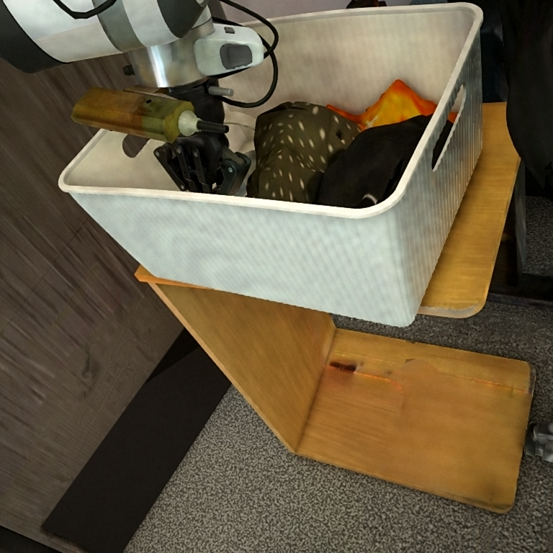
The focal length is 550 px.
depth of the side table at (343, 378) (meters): 1.251
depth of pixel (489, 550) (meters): 0.968
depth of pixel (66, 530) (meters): 1.031
